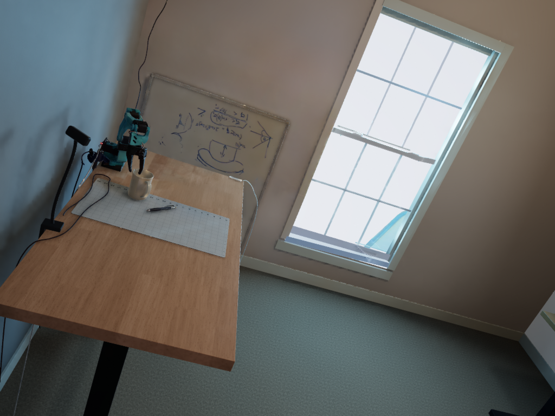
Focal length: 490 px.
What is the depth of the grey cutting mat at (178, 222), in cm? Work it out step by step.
Real size ≈ 47.7 cm
Edge pixels: (100, 200), (227, 237)
Size in pixels = √((227 − 100)² + (237 − 200)²) = 132 px
Depth = focal length × real size ÷ size in pixels = 490 × 47.7 ÷ 132 = 177.1 cm
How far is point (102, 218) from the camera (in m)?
1.66
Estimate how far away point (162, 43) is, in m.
2.76
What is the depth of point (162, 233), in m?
1.71
